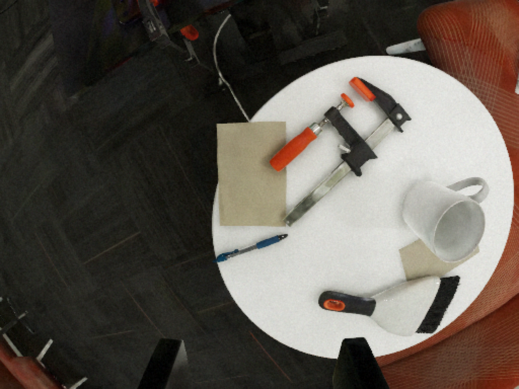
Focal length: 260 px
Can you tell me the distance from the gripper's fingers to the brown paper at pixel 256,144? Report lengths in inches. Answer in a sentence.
The straight-line distance between the gripper tips and the brown paper at pixel 256,144 is 13.6 inches.

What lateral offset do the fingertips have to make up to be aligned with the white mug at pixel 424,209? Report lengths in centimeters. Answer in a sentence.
I need to move sideways to line up with the white mug at pixel 424,209, and the move is 22.0 centimeters right.

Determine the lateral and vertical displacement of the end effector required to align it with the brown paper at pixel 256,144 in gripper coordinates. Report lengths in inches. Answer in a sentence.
Aligning the claw with the brown paper at pixel 256,144 in the tool frame takes 0.2 inches left and 2.4 inches up.

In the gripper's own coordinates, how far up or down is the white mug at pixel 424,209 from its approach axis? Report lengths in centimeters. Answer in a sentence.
The up/down offset of the white mug at pixel 424,209 from the tool axis, in the gripper's own frame, is 1.6 centimeters down.

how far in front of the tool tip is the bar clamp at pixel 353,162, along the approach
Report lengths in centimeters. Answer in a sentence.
Measured along the approach axis, the fingertips are short of the bar clamp at pixel 353,162 by 30.6 centimeters.

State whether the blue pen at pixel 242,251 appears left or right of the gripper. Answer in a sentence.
To line up with the blue pen at pixel 242,251, the gripper must shift left.

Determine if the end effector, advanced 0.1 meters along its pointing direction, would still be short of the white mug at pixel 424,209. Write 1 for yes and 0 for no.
1

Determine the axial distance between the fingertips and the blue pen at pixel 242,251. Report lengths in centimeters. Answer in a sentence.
Only counting the approach direction, the blue pen at pixel 242,251 is forward of the fingertip plane by 34.3 centimeters.

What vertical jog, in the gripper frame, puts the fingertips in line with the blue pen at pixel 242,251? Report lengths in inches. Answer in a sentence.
For the arm to point straight at the blue pen at pixel 242,251, its up/down shift in the end effector's frame is 4.6 inches down.

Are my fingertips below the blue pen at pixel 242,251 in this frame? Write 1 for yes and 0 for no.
1.

